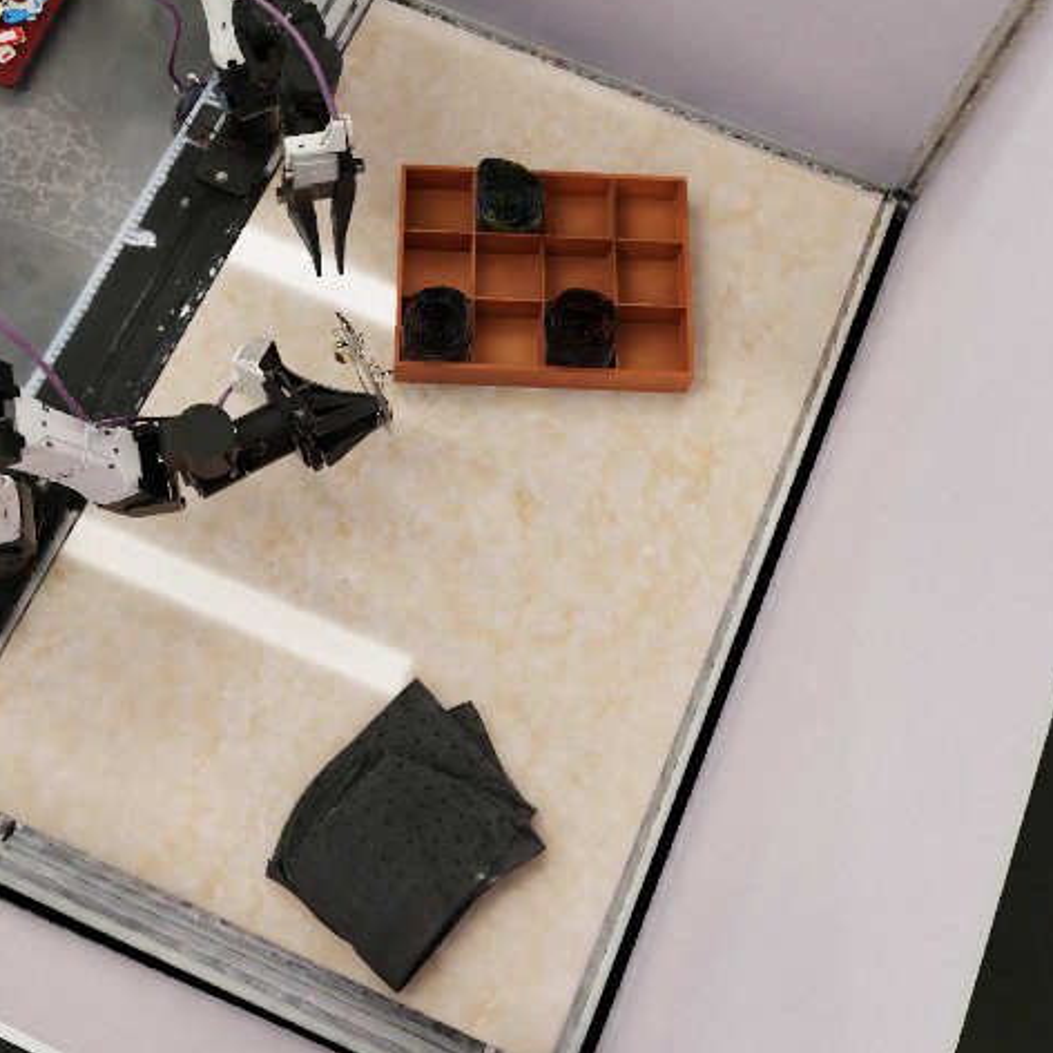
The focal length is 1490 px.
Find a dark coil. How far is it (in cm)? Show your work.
Location: (592, 324)
Edges: (580, 288), (580, 368)
Span in pixels = 368 - 288 = 80 px
Physical span ≈ 9.2 cm
Distance = focal length * physical span / span in pixels = 1490 * 9.2 / 80 = 171.3 cm
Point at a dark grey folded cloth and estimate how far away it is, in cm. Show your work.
Location: (404, 815)
Edges: (321, 922), (494, 749)
Span in pixels = sqrt((494 - 321)^2 + (922 - 749)^2) = 245 px
Physical span ≈ 25.1 cm
Distance = focal length * physical span / span in pixels = 1490 * 25.1 / 245 = 152.6 cm
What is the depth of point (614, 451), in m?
1.73
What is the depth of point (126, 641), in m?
1.62
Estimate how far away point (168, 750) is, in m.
1.58
